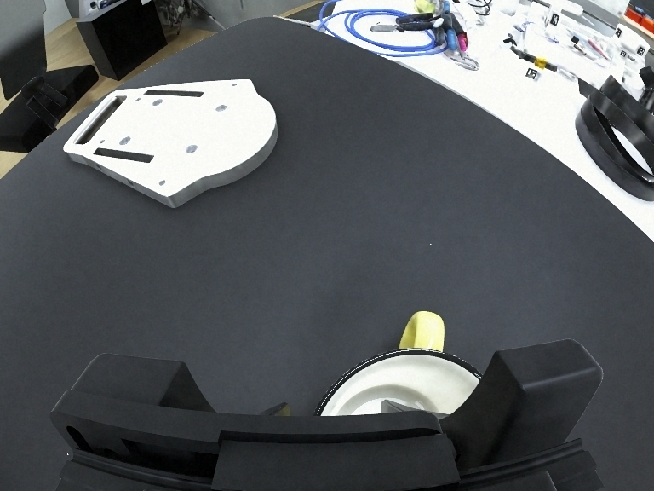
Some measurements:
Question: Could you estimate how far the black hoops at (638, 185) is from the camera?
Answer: Approximately 32.5 centimetres.

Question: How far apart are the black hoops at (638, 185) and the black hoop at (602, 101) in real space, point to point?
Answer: Approximately 13.1 centimetres.

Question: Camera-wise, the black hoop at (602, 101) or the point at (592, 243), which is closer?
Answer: The point at (592, 243).

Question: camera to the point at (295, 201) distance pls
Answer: Approximately 30.5 centimetres.

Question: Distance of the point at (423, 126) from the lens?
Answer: Approximately 35.9 centimetres.

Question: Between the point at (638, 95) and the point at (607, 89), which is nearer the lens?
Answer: The point at (607, 89).

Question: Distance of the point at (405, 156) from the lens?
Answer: Approximately 33.4 centimetres.

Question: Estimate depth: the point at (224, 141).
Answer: Approximately 32.0 centimetres.

